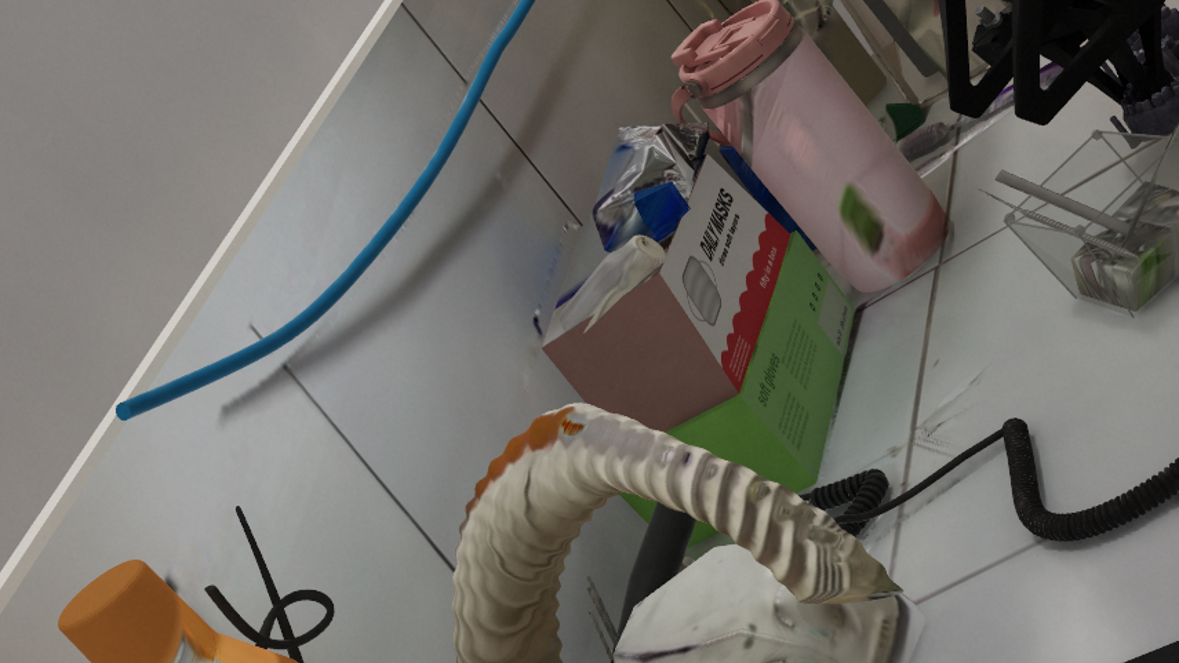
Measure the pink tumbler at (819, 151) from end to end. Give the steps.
Real size ≈ 19.3 cm
Endpoints: (753, 69), (915, 271)
Size in pixels = √((915 − 753)² + (271 − 69)²) = 259 px
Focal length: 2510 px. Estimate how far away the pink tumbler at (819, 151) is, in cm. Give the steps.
Depth = focal length × real size / size in pixels = 2510 × 19.3 / 259 = 187.0 cm
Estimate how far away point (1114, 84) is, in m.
1.689
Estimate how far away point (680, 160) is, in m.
1.741
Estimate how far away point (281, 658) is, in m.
1.194
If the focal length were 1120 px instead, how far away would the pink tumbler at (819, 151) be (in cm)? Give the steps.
Depth = focal length × real size / size in pixels = 1120 × 19.3 / 259 = 83.5 cm
